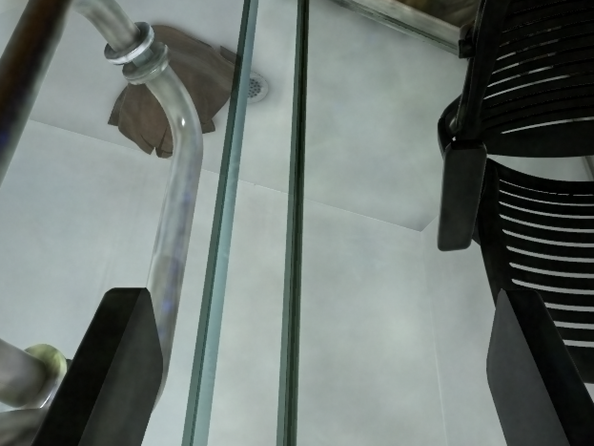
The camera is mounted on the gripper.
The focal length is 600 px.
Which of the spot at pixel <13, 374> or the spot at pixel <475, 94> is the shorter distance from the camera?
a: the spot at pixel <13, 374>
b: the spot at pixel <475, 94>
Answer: a
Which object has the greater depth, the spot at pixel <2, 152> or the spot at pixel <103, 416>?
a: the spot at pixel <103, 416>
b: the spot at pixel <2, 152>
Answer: b
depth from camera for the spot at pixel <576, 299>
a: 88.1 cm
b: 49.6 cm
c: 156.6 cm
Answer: a
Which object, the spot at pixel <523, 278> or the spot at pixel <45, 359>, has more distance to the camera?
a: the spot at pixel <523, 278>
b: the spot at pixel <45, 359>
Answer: a
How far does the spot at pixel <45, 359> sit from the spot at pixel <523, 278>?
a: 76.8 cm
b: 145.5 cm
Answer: a
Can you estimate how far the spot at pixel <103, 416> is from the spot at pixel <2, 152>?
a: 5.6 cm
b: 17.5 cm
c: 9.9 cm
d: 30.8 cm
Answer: b
